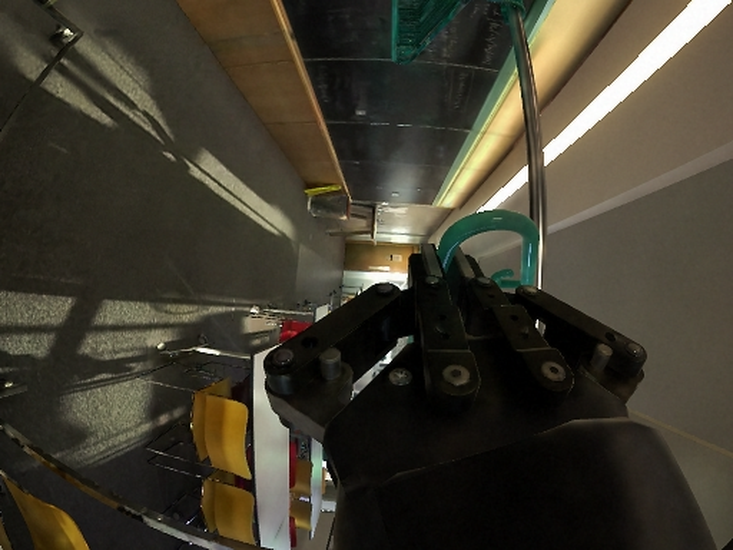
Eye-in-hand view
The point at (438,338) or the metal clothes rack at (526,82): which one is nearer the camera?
the point at (438,338)
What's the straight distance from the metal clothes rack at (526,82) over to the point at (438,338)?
about 481 mm
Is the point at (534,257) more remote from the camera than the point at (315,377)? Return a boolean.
true
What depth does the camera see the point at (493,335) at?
about 98 mm
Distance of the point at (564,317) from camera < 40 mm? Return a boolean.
false
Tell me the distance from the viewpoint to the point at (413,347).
about 95 mm
